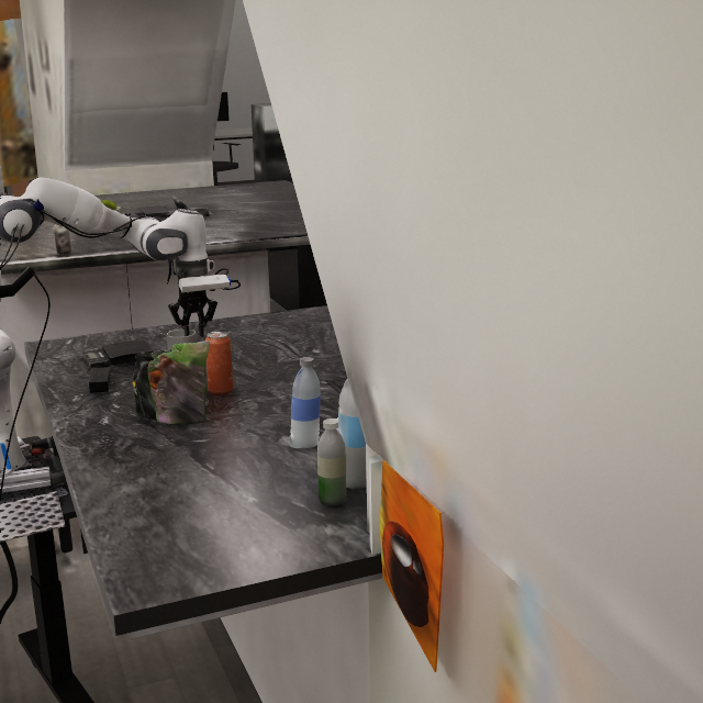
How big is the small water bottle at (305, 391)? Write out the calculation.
Actual span: about 21.3 cm
Edge pixels: (304, 449), (307, 357)
Span in the image = sqrt((307 - 304)^2 + (449 - 357)^2) = 92 px
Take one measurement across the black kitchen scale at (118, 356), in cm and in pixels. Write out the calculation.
Actual span: about 19.0 cm
Edge pixels: (84, 359), (151, 347)
Span in the image = sqrt((151 - 84)^2 + (359 - 347)^2) = 68 px
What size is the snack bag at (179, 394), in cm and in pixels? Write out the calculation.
Actual span: about 19.5 cm
Edge pixels: (179, 344), (179, 425)
Span in the image = 425 - 344 = 81 px
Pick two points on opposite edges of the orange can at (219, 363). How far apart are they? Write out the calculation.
Actual span: about 16.4 cm
Edge pixels: (217, 331), (221, 395)
Span in the image = sqrt((221 - 217)^2 + (395 - 331)^2) = 64 px
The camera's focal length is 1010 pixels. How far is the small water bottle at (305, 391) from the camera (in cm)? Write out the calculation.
Depth = focal length * actual span / span in the image = 1010 * 21.3 / 92 = 233.8 cm
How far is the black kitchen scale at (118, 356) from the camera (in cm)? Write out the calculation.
Depth = focal length * actual span / span in the image = 1010 * 19.0 / 68 = 282.2 cm
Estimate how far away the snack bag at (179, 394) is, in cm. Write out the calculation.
Depth = focal length * actual span / span in the image = 1010 * 19.5 / 81 = 243.1 cm
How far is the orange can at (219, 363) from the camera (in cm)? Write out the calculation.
Depth = focal length * actual span / span in the image = 1010 * 16.4 / 64 = 258.8 cm
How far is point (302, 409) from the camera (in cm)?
223.5
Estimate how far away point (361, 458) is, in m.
2.05
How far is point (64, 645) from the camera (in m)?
2.84
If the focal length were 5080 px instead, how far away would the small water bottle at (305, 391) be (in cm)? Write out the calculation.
Depth = focal length * actual span / span in the image = 5080 * 21.3 / 92 = 1176.1 cm
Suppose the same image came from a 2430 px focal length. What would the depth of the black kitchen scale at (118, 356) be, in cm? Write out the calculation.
Depth = focal length * actual span / span in the image = 2430 * 19.0 / 68 = 679.0 cm
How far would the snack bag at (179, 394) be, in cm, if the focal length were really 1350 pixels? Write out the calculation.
Depth = focal length * actual span / span in the image = 1350 * 19.5 / 81 = 325.0 cm
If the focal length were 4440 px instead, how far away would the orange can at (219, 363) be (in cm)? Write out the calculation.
Depth = focal length * actual span / span in the image = 4440 * 16.4 / 64 = 1137.8 cm
